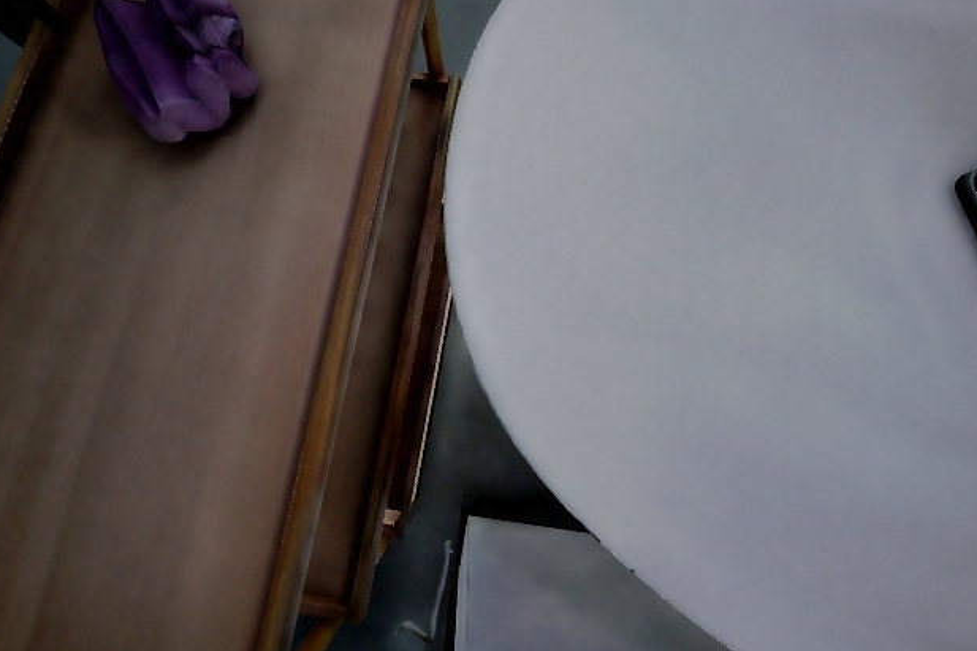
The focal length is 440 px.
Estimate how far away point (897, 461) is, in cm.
22.6
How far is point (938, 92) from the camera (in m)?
0.265
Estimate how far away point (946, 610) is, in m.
0.215
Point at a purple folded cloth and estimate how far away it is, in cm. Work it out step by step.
Location: (198, 65)
Endpoints: (112, 80), (238, 17)
Size in the image = √((238 − 112)² + (80 − 17)²) = 141 px
Physical size ≈ 9.9 cm
Distance from the camera = focal length × physical size / size in the image = 440 × 9.9 / 141 = 30.9 cm
